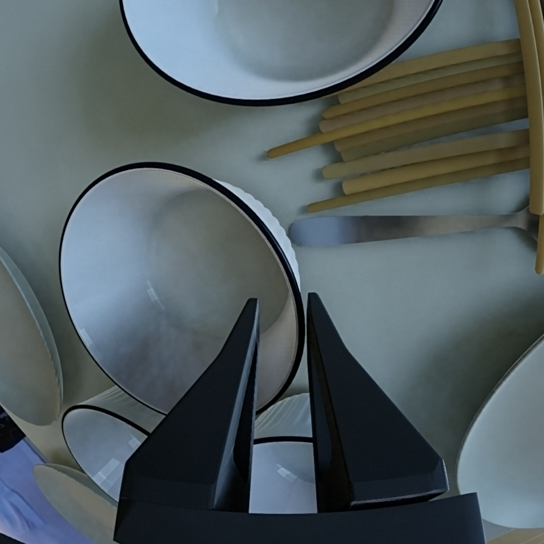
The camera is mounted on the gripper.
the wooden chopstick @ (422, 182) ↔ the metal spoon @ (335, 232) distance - 0.045 m.
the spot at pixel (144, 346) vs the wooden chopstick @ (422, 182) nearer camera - The wooden chopstick @ (422, 182).
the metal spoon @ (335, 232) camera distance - 0.161 m.
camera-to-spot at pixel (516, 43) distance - 0.104 m.
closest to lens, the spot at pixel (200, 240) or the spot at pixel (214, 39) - The spot at pixel (214, 39).
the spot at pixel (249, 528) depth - 0.053 m.
